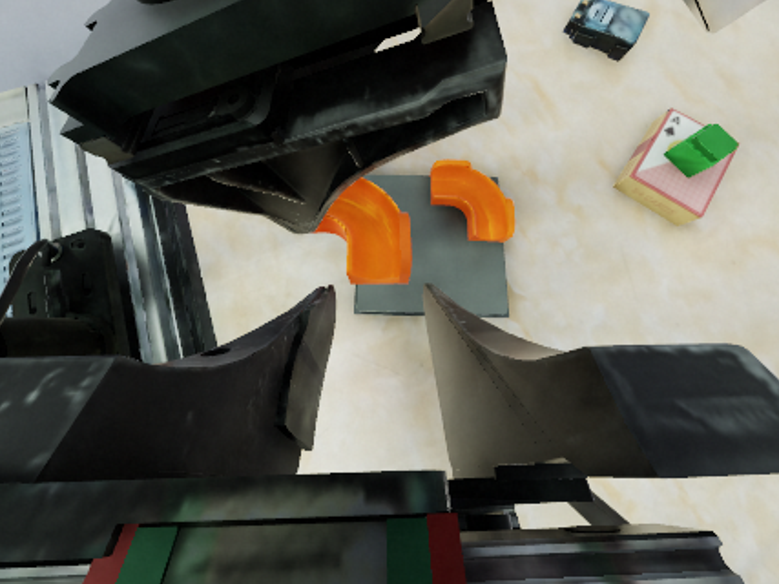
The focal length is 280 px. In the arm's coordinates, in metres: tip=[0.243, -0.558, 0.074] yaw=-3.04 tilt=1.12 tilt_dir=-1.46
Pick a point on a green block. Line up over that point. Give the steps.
Green block: pixel (716, 146)
Going straight down, the gripper lands at: (381, 300)
Gap right in the picture ≈ 0.274 m
Gap up in the picture ≈ 0.113 m
Picture right, in the arm's axes = (cos(yaw), sin(yaw)) = (cos(-3.04), sin(-3.04)) = (-0.995, -0.101)
Picture up, in the arm's axes = (-sin(yaw), cos(yaw)) = (0.101, -0.995)
Move = gap right × picture right + gap up × picture up = 0.274 × (-0.995, -0.101) + 0.113 × (0.101, -0.995) = (-0.261, -0.140) m
Target = tip + move = (0.243, -0.558) + (-0.261, -0.140) = (-0.018, -0.698) m
Length of the move = √((-0.261)² + (-0.140)²) = 0.296 m
Lined up already (within 0.02 m)? 0.296 ≥ 0.02, so no
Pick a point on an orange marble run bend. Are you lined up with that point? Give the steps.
Orange marble run bend: pixel (475, 187)
Going straight down, the gripper lands at: (381, 300)
Gap right in the picture ≈ 0.084 m
Gap up in the picture ≈ 0.096 m
Picture right, in the arm's axes = (cos(yaw), sin(yaw)) = (cos(-3.04), sin(-3.04)) = (-0.995, -0.101)
Picture up, in the arm's axes = (-sin(yaw), cos(yaw)) = (0.101, -0.995)
Move = gap right × picture right + gap up × picture up = 0.084 × (-0.995, -0.101) + 0.096 × (0.101, -0.995) = (-0.074, -0.104) m
Target = tip + move = (0.243, -0.558) + (-0.074, -0.104) = (0.169, -0.662) m
Length of the move = √((-0.074)² + (-0.104)²) = 0.128 m
Lined up (within 0.02 m)? 0.128 ≥ 0.02, so no
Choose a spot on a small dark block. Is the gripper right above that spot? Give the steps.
Small dark block: pixel (592, 28)
Going straight down, the gripper lands at: (381, 300)
Gap right in the picture ≈ 0.227 m
Gap up in the picture ≈ 0.276 m
Picture right, in the arm's axes = (cos(yaw), sin(yaw)) = (cos(-3.04), sin(-3.04)) = (-0.995, -0.101)
Picture up, in the arm's axes = (-sin(yaw), cos(yaw)) = (0.101, -0.995)
Move = gap right × picture right + gap up × picture up = 0.227 × (-0.995, -0.101) + 0.276 × (0.101, -0.995) = (-0.198, -0.298) m
Target = tip + move = (0.243, -0.558) + (-0.198, -0.298) = (0.045, -0.856) m
Length of the move = √((-0.198)² + (-0.298)²) = 0.358 m
Lined up (within 0.02 m)? 0.358 ≥ 0.02, so no
